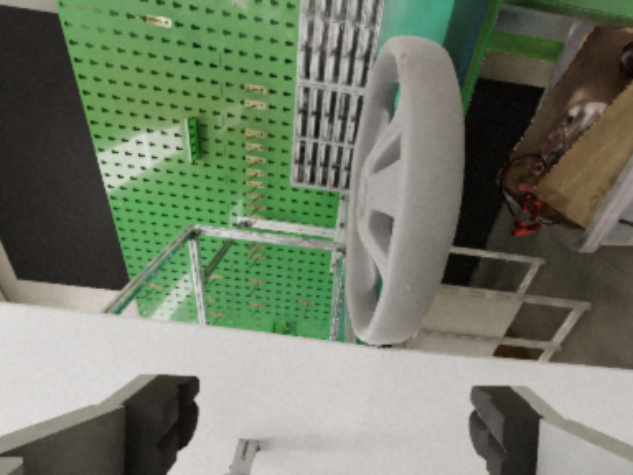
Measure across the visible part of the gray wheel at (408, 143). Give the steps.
Actual span ≈ 22.5 cm
Edges: (394, 342), (417, 36)
Span in the image = √((417 − 394)² + (342 − 36)²) = 307 px
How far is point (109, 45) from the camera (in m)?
0.980
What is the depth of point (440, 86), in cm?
18.7
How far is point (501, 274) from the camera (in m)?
1.424
